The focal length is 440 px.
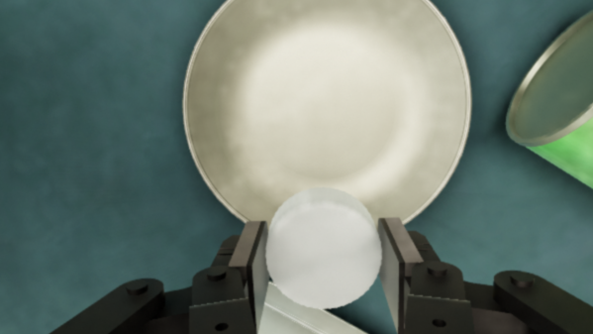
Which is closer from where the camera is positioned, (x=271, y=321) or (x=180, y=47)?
(x=180, y=47)

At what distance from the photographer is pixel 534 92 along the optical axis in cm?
19.8

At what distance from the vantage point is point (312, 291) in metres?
0.150

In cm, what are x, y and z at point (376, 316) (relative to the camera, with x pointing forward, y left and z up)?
(24.4, -4.4, -8.2)

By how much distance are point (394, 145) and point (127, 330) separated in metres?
0.156

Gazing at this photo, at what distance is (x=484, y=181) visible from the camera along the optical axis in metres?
0.223

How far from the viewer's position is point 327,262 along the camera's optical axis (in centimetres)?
14.8

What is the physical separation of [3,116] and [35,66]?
32 millimetres

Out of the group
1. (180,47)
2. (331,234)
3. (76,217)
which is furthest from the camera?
(76,217)

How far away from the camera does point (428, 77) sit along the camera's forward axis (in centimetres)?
20.6

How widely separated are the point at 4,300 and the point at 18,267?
2.4cm

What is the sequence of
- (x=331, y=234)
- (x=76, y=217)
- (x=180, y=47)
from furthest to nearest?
(x=76, y=217) > (x=180, y=47) > (x=331, y=234)

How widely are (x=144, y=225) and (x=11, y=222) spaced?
72 mm

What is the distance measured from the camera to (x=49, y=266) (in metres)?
0.245

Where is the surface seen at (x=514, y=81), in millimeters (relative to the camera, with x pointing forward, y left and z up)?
(210, -104, 41)

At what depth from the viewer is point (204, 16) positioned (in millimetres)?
209

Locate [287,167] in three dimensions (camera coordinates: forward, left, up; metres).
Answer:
(0.224, 0.004, 0.000)

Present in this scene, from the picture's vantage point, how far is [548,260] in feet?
0.760

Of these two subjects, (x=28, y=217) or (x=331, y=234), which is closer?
(x=331, y=234)

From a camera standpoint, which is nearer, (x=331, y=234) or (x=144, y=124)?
(x=331, y=234)

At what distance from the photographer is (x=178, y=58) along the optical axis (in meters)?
0.214

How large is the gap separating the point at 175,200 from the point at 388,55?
13.0cm

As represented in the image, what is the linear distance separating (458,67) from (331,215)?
0.102 m
